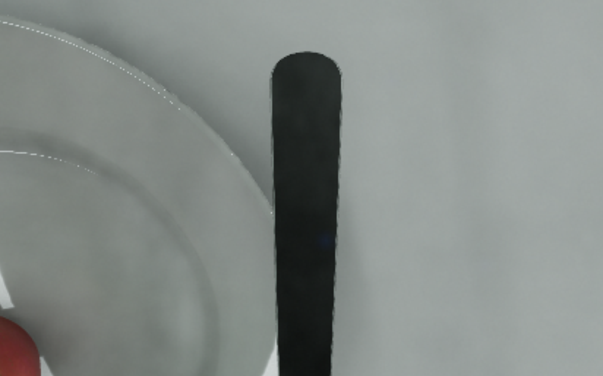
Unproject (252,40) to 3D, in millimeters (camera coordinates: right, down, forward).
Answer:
(-21, -61, 153)

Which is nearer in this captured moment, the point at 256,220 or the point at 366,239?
the point at 256,220

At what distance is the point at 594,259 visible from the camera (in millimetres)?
182

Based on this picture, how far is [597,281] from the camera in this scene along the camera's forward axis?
0.184m

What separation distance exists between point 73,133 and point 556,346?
0.242m

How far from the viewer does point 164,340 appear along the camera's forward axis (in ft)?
0.527

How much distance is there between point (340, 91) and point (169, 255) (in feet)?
0.362

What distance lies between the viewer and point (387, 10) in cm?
15.5

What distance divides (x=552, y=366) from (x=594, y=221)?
7.6 cm

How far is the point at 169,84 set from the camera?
15.3 centimetres

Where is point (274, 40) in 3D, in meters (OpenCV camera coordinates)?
(-0.012, -0.061, 0.153)

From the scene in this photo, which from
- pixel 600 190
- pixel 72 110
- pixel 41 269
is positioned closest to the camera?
pixel 72 110

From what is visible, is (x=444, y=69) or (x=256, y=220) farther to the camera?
(x=444, y=69)

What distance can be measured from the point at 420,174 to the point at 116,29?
143 millimetres

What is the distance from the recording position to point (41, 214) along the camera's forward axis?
0.146 metres

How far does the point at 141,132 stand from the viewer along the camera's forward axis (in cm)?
13.1

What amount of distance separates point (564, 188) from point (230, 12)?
16.6 cm

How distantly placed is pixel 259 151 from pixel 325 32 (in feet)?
0.183

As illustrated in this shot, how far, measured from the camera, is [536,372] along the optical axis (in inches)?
7.48

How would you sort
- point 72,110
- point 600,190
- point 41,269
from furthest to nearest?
point 600,190
point 41,269
point 72,110

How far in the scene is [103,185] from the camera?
147 millimetres

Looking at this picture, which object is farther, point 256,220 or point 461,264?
point 461,264

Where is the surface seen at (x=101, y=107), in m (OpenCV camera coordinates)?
(-0.072, -0.029, 0.128)
